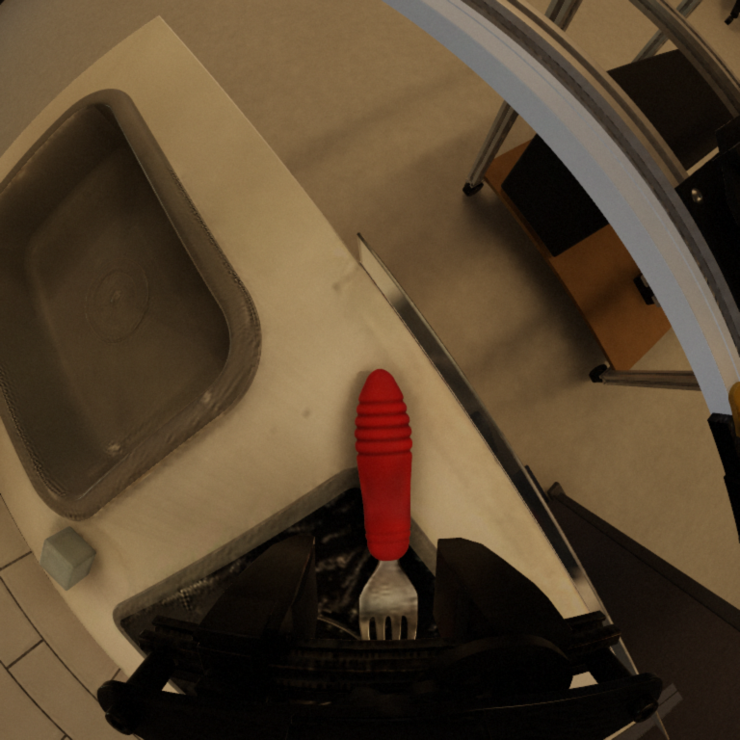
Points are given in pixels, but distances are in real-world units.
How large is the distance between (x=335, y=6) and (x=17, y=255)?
1013mm

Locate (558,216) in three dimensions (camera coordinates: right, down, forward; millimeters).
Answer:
(289, -236, 510)

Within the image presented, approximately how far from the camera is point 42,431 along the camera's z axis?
182mm

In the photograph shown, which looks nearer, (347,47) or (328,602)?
(328,602)

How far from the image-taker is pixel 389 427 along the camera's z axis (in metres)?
0.147

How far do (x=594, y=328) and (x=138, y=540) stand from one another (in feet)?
2.298

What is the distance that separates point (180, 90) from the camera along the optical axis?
0.540 ft

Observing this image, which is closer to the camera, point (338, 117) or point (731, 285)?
point (731, 285)

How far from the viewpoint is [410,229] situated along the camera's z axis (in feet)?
2.272

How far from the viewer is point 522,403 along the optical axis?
69.1 centimetres

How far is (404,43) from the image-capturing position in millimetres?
691

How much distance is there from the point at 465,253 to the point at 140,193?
58.7cm

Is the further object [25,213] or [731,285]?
[25,213]

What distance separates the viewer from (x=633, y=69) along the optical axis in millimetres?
309

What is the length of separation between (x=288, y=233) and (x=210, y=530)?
14.5 centimetres

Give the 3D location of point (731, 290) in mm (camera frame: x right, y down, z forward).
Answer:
(178, -39, 127)

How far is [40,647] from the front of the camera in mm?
125

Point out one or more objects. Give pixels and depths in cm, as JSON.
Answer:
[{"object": "light gray block", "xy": [58, 558], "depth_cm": 14.1}]
